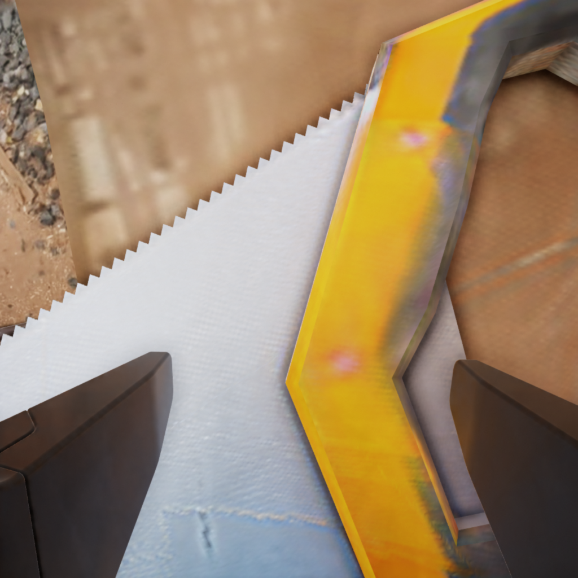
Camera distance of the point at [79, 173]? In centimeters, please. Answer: roughly 15.6 centimeters
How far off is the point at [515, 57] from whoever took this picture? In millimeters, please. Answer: roughly 139 millimeters
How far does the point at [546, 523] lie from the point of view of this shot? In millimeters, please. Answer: roughly 76 millimeters
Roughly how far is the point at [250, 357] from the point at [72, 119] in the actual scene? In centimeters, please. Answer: roughly 8.6 centimeters
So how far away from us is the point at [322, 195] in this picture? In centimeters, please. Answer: roughly 14.2 centimeters
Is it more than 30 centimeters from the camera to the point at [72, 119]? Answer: no
